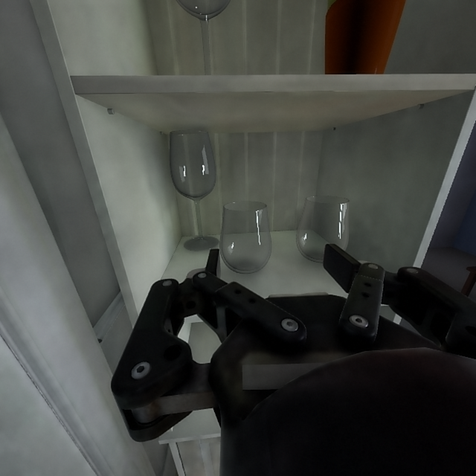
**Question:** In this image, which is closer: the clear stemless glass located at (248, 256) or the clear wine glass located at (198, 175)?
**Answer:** The clear stemless glass

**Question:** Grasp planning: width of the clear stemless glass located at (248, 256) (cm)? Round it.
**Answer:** 8 cm

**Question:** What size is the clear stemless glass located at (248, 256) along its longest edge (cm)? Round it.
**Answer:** 13 cm

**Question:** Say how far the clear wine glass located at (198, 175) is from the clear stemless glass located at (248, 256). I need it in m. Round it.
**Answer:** 0.18 m

